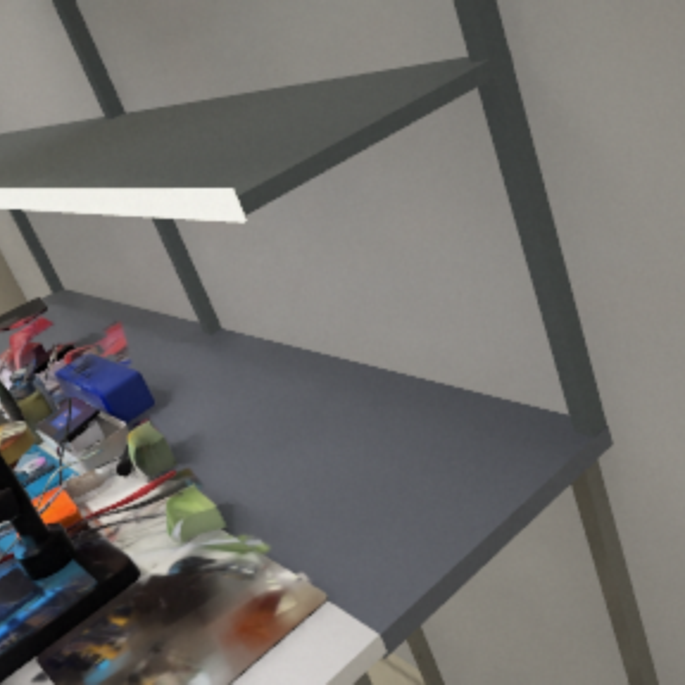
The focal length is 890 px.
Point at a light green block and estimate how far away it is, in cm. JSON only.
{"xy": [181, 512], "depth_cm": 116.9}
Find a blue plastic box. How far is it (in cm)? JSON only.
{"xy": [117, 388], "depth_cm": 154.5}
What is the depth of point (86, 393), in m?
1.593
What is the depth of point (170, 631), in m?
1.012
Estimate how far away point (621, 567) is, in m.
1.176
